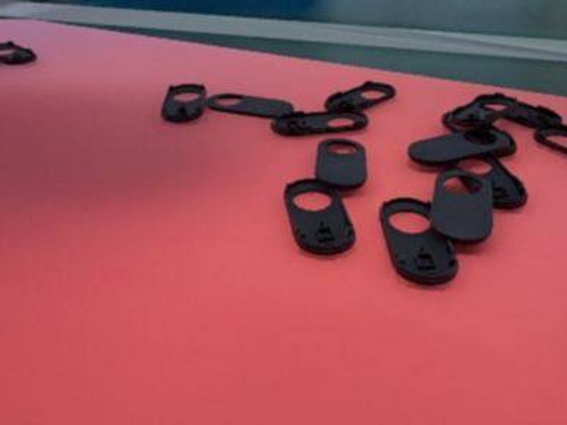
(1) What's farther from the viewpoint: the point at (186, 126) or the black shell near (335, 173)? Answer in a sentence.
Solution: Between the point at (186, 126) and the black shell near (335, 173), the one lying at greater depth is the point at (186, 126).
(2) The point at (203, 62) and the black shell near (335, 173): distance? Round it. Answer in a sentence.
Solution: Measured in 3D, the distance from the point at (203, 62) to the black shell near (335, 173) is 0.12 meters.
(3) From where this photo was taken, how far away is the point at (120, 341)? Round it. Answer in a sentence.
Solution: In this image, the depth of the point at (120, 341) is roughly 0.10 meters.
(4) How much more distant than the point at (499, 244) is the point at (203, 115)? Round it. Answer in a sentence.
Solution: Measured from the camera, the point at (203, 115) sits behind the point at (499, 244) by 0.07 meters.
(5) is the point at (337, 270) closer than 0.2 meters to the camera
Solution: Yes.
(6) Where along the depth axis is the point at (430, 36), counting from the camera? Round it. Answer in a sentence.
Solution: The distance from the camera to the point at (430, 36) is 0.32 meters.
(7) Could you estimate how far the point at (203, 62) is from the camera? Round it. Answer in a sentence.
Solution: The image puts the point at (203, 62) at a depth of 0.24 meters.
